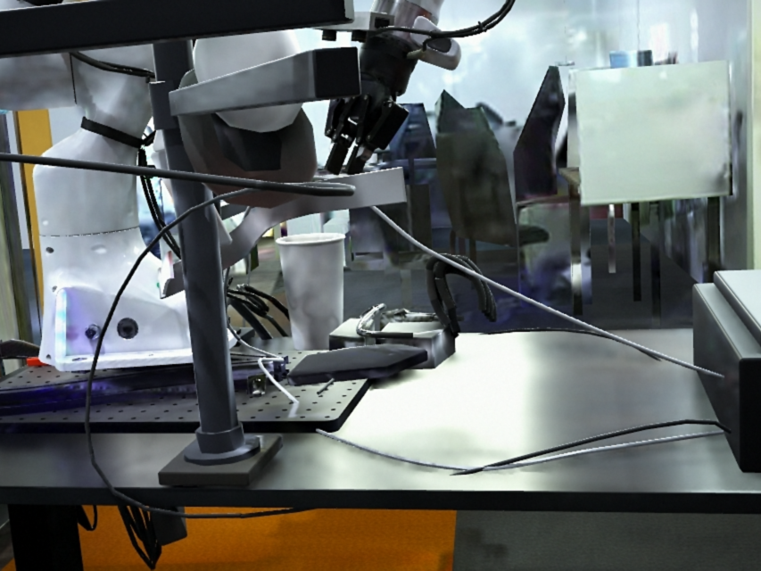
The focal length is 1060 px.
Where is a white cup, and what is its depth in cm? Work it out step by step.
Pixel: (318, 281)
Opposite edges: (285, 291), (343, 291)
Apparent size = 343 − 285 = 58 px
Real size ≈ 7.5 cm
Depth = focal length × real size / apparent size = 1060 × 7.5 / 58 = 137.1 cm
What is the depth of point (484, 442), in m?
0.972
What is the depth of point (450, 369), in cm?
124.6
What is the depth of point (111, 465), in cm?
97.8
